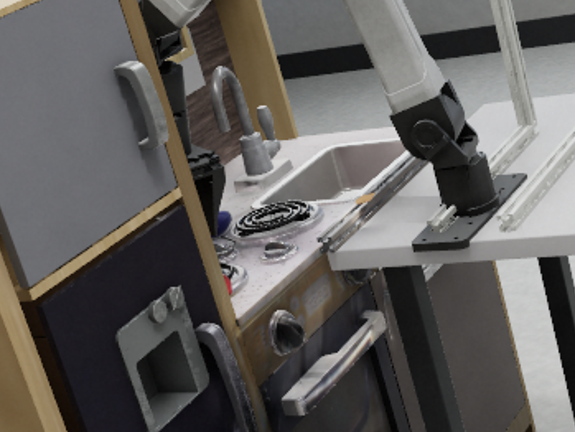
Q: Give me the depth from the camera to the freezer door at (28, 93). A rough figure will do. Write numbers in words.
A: One hundred thirty-nine centimetres.
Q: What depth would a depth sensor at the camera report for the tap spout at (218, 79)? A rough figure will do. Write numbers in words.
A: Two hundred five centimetres.
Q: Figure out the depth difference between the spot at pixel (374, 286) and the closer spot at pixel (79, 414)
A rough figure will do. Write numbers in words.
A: Fifty centimetres.
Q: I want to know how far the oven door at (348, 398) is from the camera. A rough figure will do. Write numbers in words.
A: One hundred eighty-seven centimetres.
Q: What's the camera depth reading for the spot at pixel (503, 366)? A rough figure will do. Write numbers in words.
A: Two hundred twenty-five centimetres.
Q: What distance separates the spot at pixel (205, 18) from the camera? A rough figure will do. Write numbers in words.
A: Two hundred twenty-eight centimetres.
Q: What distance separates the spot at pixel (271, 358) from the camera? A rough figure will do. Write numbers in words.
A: One hundred seventy centimetres.
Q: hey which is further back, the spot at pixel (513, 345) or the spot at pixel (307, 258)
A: The spot at pixel (513, 345).
